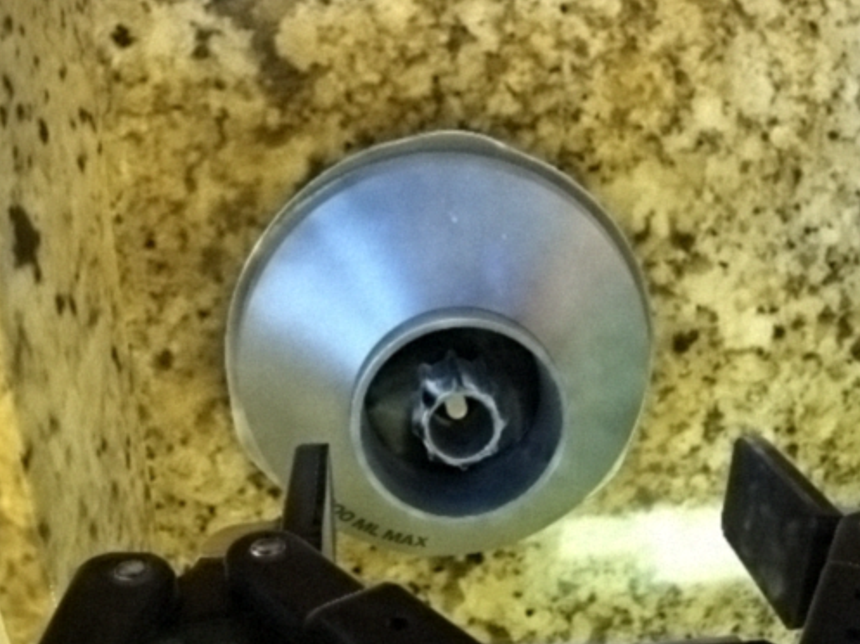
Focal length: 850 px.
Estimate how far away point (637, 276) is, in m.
0.26
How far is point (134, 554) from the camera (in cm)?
11.2
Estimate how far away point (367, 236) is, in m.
0.23
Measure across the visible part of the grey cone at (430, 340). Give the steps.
Actual size ≈ 12.9 cm
Edges: (252, 252), (631, 441)
Size in pixels = √((631 − 252)² + (441 − 252)²) = 424 px
